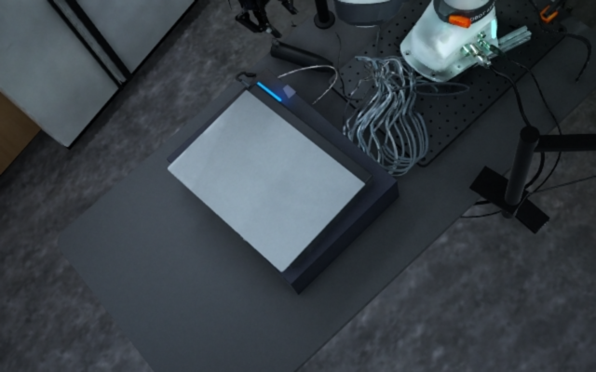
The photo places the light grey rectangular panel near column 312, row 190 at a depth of 1.46 m.
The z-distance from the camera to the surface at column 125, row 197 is 1.68 m.
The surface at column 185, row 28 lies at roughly 3.01 m from the camera.
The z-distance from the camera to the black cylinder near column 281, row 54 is 1.71 m.
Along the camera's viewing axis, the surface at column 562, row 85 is 1.60 m out.
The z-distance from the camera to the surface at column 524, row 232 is 2.47 m.
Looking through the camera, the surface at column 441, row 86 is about 1.63 m away.
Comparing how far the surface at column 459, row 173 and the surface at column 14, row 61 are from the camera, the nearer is the surface at column 459, row 173.
